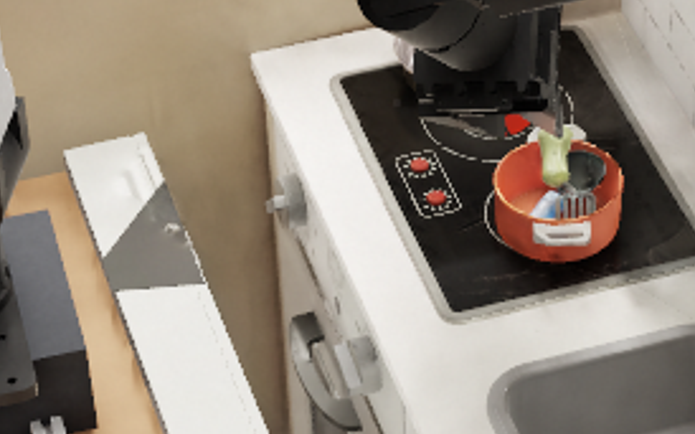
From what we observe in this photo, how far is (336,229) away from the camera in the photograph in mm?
1802

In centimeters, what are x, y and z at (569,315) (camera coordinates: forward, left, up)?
(173.1, -14.1, -6.3)

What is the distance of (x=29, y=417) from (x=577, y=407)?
0.348 m

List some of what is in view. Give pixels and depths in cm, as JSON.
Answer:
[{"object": "oven knob", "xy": [351, 364], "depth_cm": 178.3}]

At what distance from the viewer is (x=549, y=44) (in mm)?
1600

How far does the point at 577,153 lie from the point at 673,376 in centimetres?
17.1

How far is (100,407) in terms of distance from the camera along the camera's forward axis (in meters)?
1.779

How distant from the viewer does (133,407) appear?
1.778 metres

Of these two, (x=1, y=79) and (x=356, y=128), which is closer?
(x=1, y=79)

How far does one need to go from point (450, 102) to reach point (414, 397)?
0.635 ft

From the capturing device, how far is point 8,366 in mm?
1700

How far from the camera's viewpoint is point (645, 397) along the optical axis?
171.8 cm

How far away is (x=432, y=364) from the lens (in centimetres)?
170.3

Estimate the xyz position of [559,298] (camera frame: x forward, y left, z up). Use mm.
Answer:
(1740, -135, -52)

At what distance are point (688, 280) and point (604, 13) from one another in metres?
0.286

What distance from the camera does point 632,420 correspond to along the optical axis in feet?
5.652
